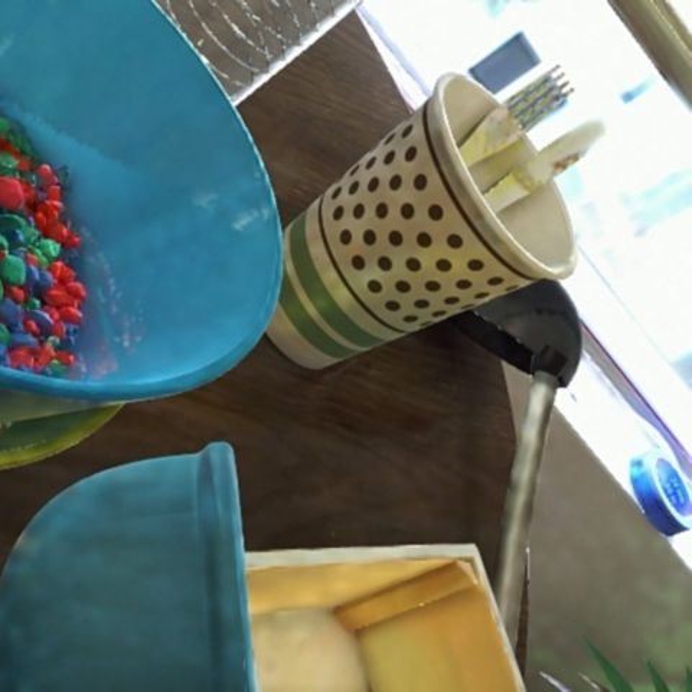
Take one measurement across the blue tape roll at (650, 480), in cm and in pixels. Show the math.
True size ≈ 9.3 cm
Opposite edges: (643, 452), (682, 531)
Size in the image = √((682 - 643)² + (531 - 452)²) = 88 px
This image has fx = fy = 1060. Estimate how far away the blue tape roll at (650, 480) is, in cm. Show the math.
Distance = focal length · true size / size in the image = 1060 · 9.3 / 88 = 112.0 cm
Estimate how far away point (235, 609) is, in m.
0.119
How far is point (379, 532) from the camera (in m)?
0.440
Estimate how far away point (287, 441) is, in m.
0.422
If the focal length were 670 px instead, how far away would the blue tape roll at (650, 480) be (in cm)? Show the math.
Distance = focal length · true size / size in the image = 670 · 9.3 / 88 = 70.8 cm
